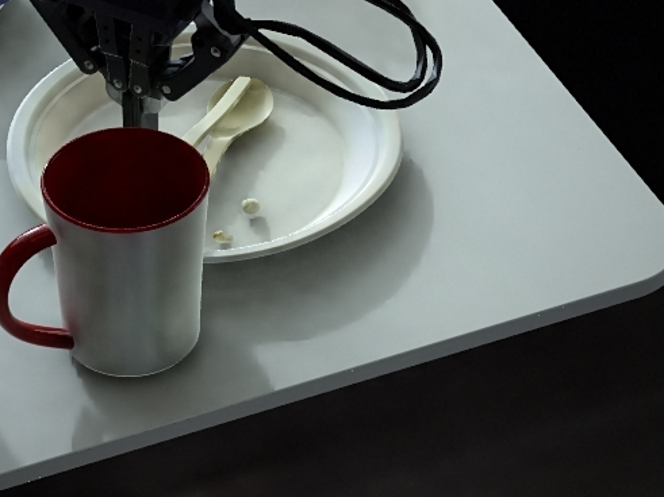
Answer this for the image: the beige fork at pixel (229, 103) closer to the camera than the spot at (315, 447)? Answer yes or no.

Yes.

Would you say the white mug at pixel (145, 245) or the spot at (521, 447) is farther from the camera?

The spot at (521, 447).

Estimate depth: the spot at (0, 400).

2.08 m.

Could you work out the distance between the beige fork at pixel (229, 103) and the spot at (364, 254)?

0.14 m.

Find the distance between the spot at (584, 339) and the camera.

3.25 m.

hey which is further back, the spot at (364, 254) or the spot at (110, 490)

The spot at (110, 490).

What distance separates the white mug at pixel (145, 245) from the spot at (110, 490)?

1.10 m.

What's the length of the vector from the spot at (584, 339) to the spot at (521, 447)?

0.14 m.

